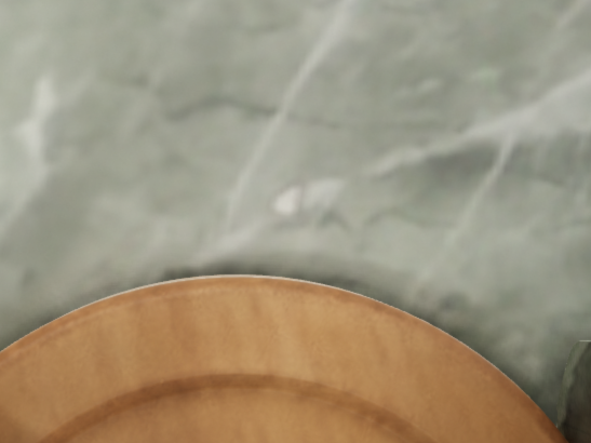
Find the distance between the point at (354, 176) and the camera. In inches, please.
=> Roughly 4.5 in.
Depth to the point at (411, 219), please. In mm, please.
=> Around 115 mm.
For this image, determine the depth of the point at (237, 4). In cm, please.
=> Somewhere near 11.4 cm.
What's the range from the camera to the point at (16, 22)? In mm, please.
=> Somewhere near 111 mm.
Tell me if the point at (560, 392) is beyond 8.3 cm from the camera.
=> Yes
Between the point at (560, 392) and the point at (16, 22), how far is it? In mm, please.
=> About 77 mm apart.
